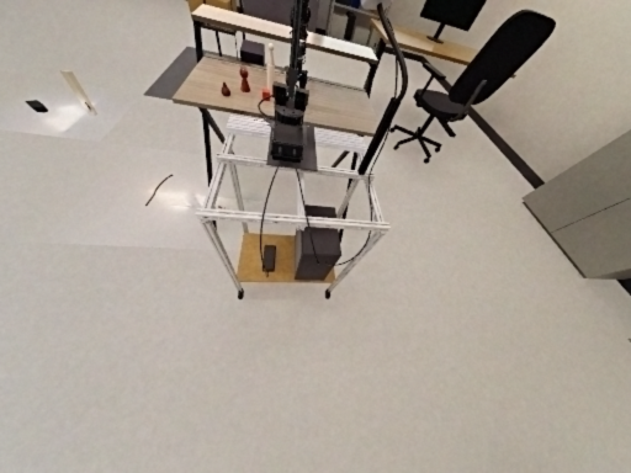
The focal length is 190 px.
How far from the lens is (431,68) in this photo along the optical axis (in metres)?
1.620

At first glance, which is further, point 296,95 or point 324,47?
point 324,47

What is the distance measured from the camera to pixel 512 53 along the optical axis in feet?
4.525

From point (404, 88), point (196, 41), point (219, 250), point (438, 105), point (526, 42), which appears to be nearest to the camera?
point (404, 88)

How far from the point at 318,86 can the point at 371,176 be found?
24.84 inches

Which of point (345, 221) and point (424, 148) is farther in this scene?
point (424, 148)

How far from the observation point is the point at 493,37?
1.269m

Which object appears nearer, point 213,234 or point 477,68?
point 213,234

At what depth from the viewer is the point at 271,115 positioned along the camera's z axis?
71.8cm

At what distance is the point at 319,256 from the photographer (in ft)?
2.424

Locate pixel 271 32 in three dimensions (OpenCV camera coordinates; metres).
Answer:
(-0.187, -0.870, 0.808)

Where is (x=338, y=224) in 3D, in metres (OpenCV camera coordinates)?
(0.061, -0.031, 0.504)

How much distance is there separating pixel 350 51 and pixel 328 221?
0.918 meters

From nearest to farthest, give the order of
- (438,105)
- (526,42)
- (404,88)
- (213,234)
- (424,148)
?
(404,88) → (213,234) → (526,42) → (438,105) → (424,148)

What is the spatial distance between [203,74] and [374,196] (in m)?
0.857

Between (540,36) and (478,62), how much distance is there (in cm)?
37.8

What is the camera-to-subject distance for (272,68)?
0.744 m

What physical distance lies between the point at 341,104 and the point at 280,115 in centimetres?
45.2

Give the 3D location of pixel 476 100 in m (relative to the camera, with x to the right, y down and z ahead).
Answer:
(1.437, -1.216, 1.693)

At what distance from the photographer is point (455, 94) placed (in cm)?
159.7

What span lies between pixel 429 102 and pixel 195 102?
2.026 meters

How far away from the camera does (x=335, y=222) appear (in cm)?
51.3

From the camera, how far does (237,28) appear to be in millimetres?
782
